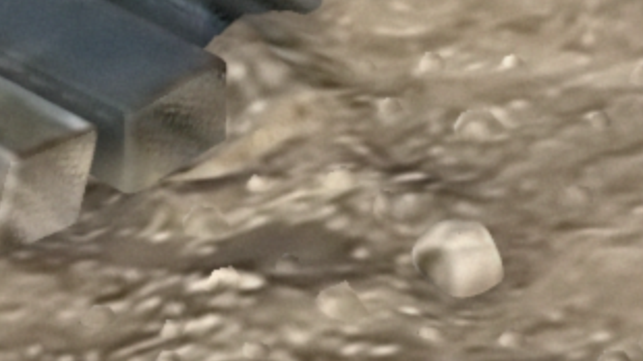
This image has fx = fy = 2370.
[request] Is it more than 20 cm from the camera to the point at (135, 79)?
(a) No (b) Yes
[reply] b
[request] Could you estimate how far the point at (121, 36) is from the camera?
(a) 64.0 cm (b) 45.1 cm
[reply] b
[request] Please report the distance between the lens and the point at (92, 140).
(a) 42.5 cm (b) 28.3 cm
[reply] a
[request] Please tell me the depth of the point at (127, 106) as seen from the camera.
(a) 69.3 cm (b) 43.0 cm
[reply] b
